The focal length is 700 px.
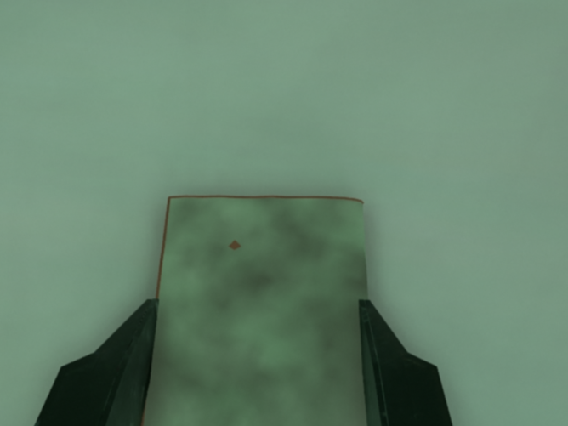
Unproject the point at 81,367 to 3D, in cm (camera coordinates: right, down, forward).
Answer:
(-3.9, 3.0, 13.6)

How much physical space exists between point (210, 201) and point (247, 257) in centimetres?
2.0

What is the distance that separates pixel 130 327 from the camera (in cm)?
15.2

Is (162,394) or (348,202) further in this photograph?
(348,202)

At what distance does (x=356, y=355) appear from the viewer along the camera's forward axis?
0.161 metres

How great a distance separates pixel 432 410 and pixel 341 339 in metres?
0.041

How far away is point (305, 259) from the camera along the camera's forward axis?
0.174 m

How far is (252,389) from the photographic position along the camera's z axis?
157 mm

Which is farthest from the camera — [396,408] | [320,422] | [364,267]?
[364,267]

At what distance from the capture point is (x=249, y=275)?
0.172 metres

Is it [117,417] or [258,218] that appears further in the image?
[258,218]

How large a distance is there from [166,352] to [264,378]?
24mm

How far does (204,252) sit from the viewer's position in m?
0.176

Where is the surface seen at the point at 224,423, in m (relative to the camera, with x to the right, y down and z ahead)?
(-0.013, 0.046, 0.152)

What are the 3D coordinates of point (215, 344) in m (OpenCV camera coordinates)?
(-0.016, 0.031, 0.162)

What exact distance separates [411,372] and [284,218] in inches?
2.41

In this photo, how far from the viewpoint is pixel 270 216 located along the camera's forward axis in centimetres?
18.1

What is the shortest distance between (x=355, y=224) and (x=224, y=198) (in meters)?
0.035

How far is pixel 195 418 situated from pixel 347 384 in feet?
0.113

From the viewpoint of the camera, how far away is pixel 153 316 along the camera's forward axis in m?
0.162

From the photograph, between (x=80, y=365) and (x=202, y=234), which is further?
(x=202, y=234)

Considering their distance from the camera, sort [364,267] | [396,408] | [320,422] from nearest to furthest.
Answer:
[396,408] → [320,422] → [364,267]

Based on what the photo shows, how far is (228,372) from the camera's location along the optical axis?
0.160 m
